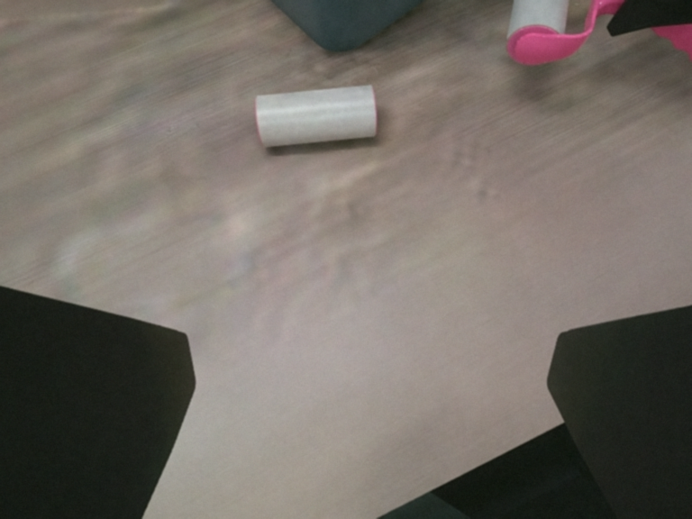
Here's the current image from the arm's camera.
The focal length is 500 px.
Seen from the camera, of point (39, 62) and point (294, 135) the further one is point (39, 62).
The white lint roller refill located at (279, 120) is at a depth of 41cm.
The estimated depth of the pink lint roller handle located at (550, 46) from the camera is 39cm.
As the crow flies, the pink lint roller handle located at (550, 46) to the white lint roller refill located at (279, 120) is 22cm.
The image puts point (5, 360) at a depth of 4cm.
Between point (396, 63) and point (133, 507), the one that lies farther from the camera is point (396, 63).
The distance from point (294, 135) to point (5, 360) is 40cm.
